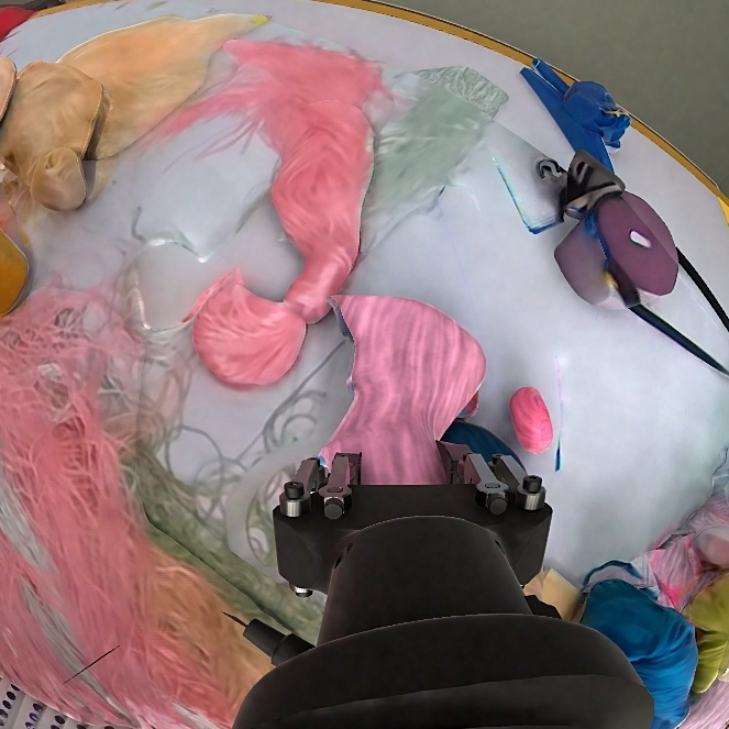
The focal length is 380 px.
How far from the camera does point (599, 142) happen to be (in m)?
0.434

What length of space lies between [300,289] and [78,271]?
0.211 metres

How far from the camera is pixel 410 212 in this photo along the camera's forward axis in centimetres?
34.6

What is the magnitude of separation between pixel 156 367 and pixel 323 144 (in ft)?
0.829

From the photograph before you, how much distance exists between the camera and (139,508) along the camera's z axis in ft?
0.729

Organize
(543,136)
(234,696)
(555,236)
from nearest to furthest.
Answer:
(234,696) < (555,236) < (543,136)

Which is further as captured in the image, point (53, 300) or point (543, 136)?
point (543, 136)

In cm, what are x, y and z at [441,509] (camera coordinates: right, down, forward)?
(2.5, 4.7, 11.6)

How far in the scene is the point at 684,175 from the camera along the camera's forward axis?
1.824 feet

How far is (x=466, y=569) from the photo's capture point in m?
0.064

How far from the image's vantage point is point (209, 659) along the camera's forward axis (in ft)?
0.600

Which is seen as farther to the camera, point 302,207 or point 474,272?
point 474,272

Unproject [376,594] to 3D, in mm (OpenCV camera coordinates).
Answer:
(2, 42, 61)

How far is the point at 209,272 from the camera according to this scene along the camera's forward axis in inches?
11.49

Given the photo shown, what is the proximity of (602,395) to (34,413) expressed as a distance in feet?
1.651

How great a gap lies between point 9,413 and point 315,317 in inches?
10.27

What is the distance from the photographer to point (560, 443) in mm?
307
